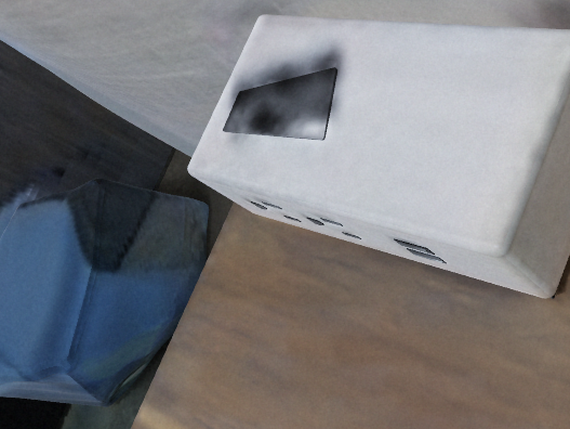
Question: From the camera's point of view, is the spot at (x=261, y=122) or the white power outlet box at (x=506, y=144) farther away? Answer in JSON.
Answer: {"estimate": "spot at (x=261, y=122)"}

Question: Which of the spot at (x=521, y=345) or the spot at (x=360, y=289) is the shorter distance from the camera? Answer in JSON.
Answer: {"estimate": "spot at (x=521, y=345)"}

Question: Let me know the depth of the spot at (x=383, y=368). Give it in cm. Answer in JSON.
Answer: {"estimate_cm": 27}

